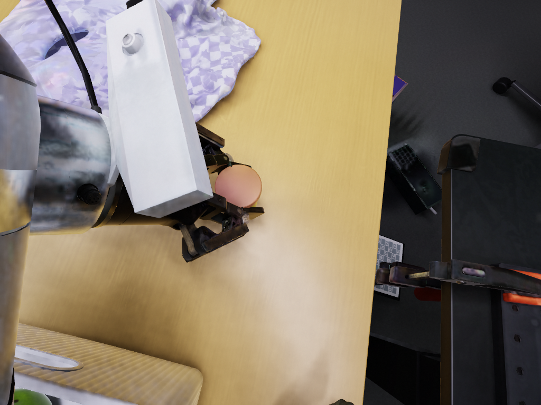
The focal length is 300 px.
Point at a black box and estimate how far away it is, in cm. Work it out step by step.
Pixel: (408, 169)
Edge pixels: (393, 151), (436, 213)
Size in the image = √((436 − 393)² + (213 − 151)²) = 75 px
Physical size ≈ 27.9 cm
Depth = focal length × physical size ÷ size in the image = 300 × 27.9 ÷ 75 = 111.6 cm
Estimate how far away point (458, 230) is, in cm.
30.2
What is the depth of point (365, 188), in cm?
39.8
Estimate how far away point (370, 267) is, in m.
0.367
